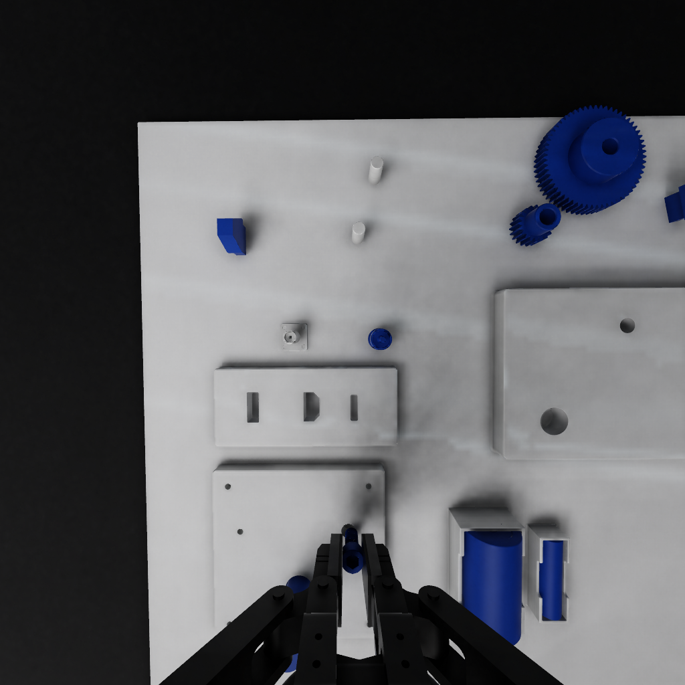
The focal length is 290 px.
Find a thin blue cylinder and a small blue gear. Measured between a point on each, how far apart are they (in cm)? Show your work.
Thin blue cylinder: pixel (548, 607), depth ≈ 18.4 cm
Small blue gear: pixel (536, 221), depth ≈ 17.1 cm
Difference across the image ≈ 23.6 cm
Depth difference = 18.4 - 17.1 = 1.3 cm
Straight-line distance = √(difference across the image² + depth difference²) = √(23.6² + 1.3²) = 23.6 cm
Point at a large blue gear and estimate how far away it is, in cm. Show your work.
Location: (586, 177)
Opposite edges: (554, 125), (625, 196)
Size in pixels = √((625 - 554)² + (196 - 125)²) = 100 px
Physical size ≈ 6.2 cm
Distance from the camera = focal length · physical size / size in pixels = 290 · 6.2 / 100 = 18.0 cm
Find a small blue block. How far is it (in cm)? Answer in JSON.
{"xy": [231, 236], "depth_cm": 16.8}
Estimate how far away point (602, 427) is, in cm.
18.1
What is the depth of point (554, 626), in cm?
19.8
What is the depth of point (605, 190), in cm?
18.1
